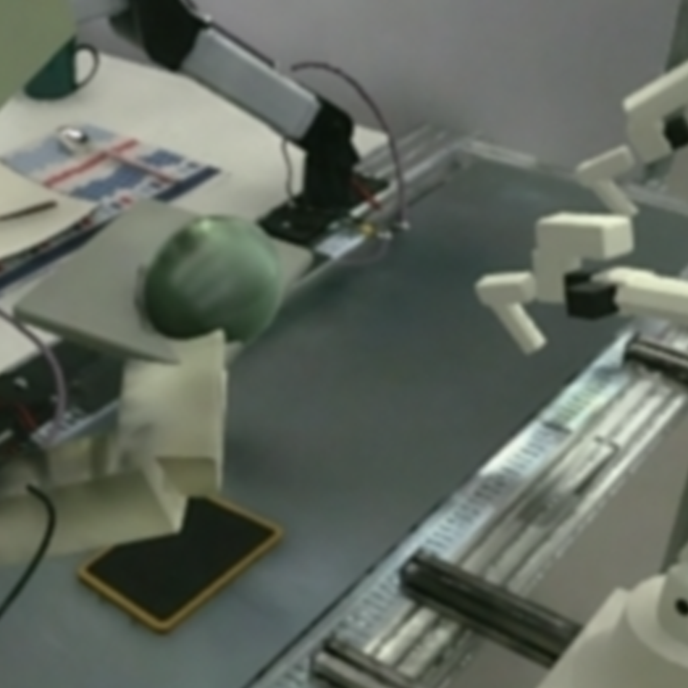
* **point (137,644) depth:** 3 feet.
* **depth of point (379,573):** 3 feet.
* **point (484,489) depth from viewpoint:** 4 feet.
